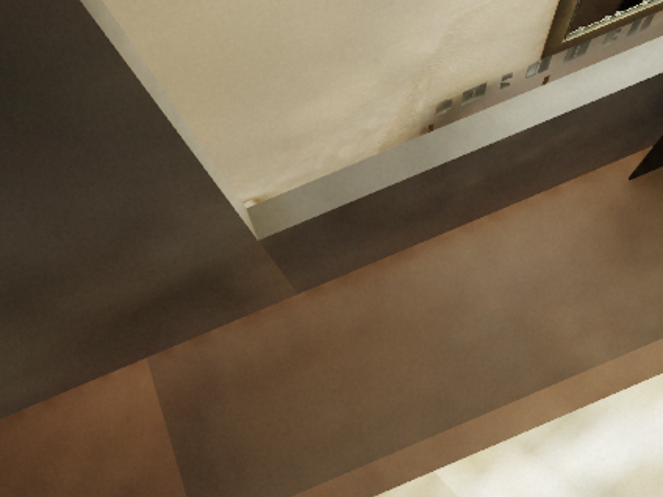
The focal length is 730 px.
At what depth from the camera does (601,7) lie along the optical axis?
1.700 m

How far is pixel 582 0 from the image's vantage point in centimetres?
163.3

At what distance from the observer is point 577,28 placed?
176.4 centimetres

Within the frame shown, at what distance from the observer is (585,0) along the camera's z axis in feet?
5.376

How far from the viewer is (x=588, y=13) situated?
5.597ft
